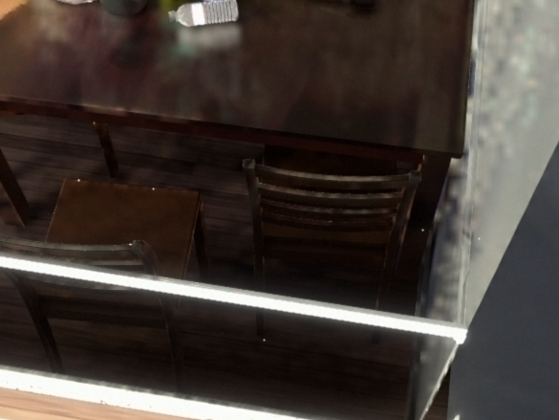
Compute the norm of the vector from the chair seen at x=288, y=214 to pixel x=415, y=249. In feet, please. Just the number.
1.6
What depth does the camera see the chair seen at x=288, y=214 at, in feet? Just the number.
7.7
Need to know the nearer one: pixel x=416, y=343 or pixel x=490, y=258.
pixel x=490, y=258
